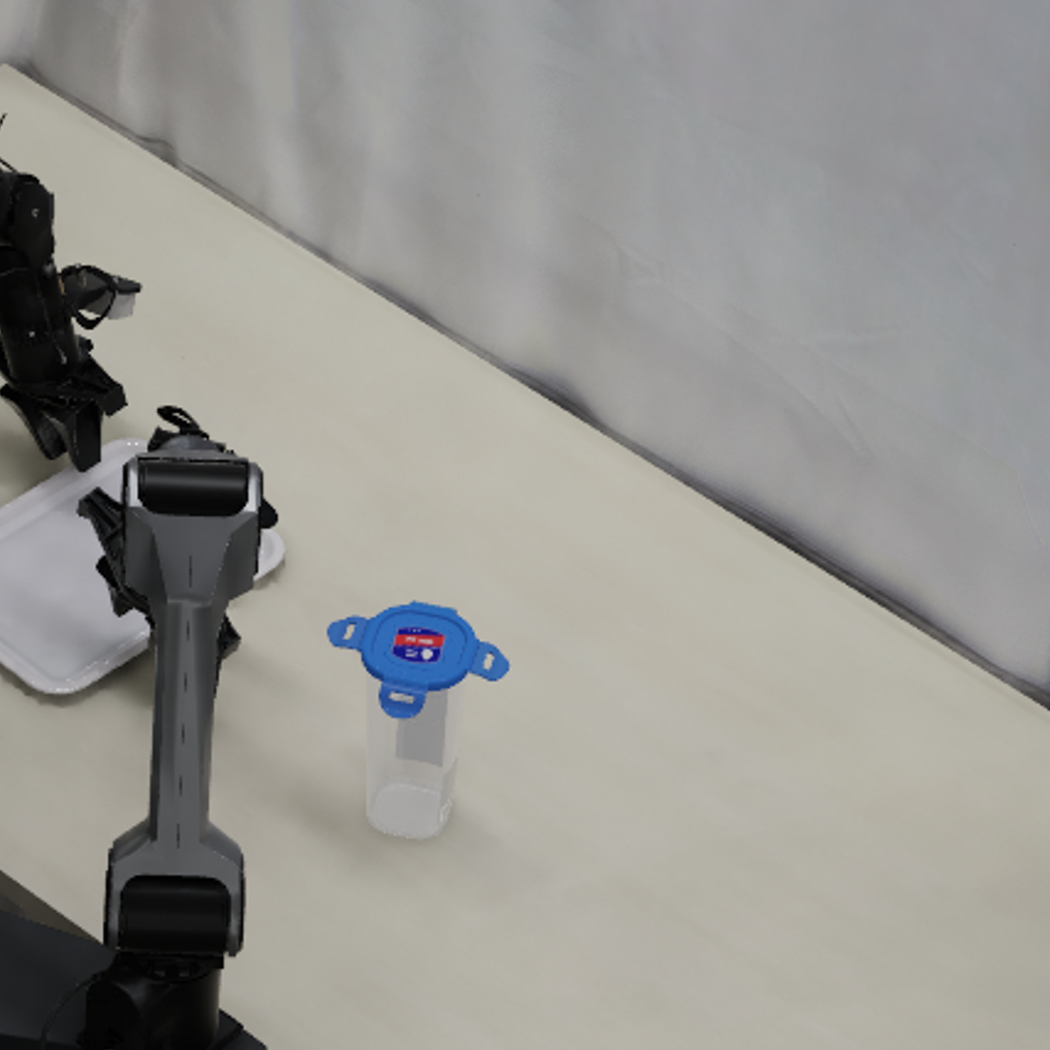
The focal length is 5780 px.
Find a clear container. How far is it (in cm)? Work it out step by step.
Pixel: (409, 770)
Edge pixels: (366, 753), (456, 758)
Size in the image = sqrt((456 - 366)**2 + (758 - 753)**2) = 90 px
Real size ~ 6.7 cm
Depth = focal length * real size / size in the image = 5780 * 6.7 / 90 = 430.3 cm
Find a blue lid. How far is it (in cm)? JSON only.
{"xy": [416, 635], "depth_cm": 421.7}
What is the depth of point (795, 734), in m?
4.40
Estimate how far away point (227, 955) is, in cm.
402.8
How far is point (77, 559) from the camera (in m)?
4.52
